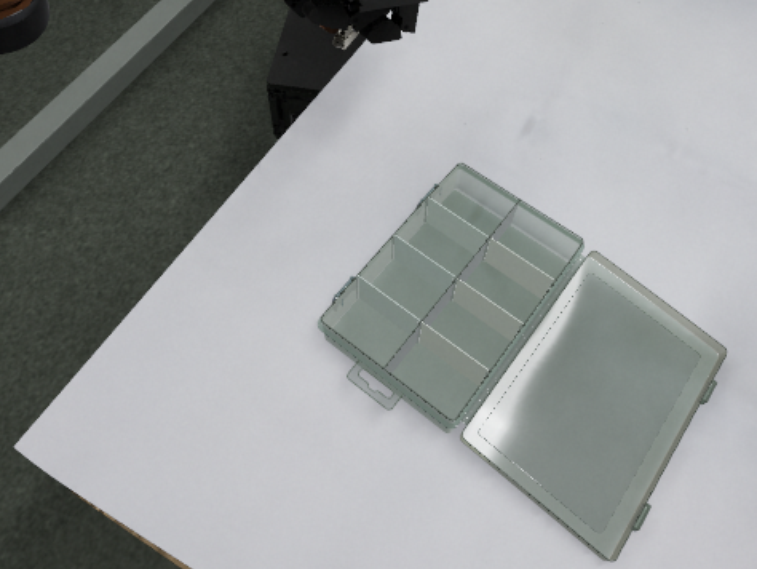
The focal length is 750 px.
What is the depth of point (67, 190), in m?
1.437
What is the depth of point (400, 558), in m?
0.524
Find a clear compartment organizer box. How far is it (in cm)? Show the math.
Position in the image: (459, 320)
Opposite edges: (378, 250), (672, 454)
Size in pixels = √((672 − 378)² + (454 − 250)²) = 358 px
Real size ≈ 27.7 cm
Depth = focal length × real size / size in pixels = 750 × 27.7 / 358 = 58.0 cm
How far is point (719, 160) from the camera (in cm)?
72.7
